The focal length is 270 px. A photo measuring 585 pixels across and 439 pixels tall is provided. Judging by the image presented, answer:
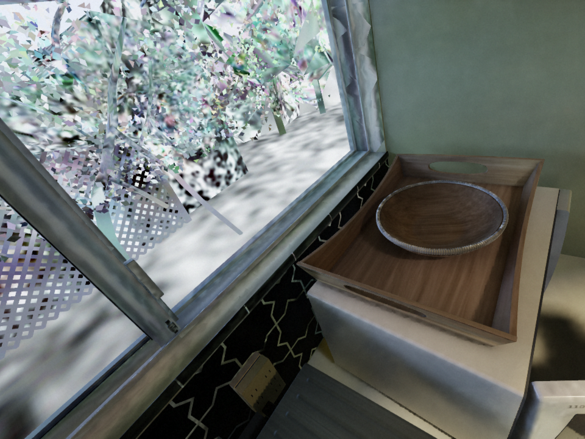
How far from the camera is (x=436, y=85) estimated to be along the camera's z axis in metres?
0.71

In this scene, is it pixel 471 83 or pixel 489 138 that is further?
pixel 489 138

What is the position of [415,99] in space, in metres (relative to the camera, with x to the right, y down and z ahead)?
(0.377, -0.359, 0.769)

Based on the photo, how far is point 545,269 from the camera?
418 mm

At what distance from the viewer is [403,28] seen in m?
0.69

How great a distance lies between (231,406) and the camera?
57.0cm

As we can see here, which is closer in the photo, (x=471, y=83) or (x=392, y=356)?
(x=392, y=356)

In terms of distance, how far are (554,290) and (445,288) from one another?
20.23 inches

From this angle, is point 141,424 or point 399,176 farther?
point 399,176

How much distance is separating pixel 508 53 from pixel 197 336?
909 millimetres

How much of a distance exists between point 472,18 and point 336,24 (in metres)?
0.37

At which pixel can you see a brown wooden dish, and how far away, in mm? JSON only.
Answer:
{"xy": [461, 226], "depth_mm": 539}

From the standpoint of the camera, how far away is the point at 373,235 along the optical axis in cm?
62.4

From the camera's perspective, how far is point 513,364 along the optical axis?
332 millimetres

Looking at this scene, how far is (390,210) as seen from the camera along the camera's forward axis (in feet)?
2.02

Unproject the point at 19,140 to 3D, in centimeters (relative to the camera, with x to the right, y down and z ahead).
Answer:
(-32.8, -9.7, 38.7)

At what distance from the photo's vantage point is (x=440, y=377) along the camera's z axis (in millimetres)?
407

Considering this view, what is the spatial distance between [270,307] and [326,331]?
139 millimetres
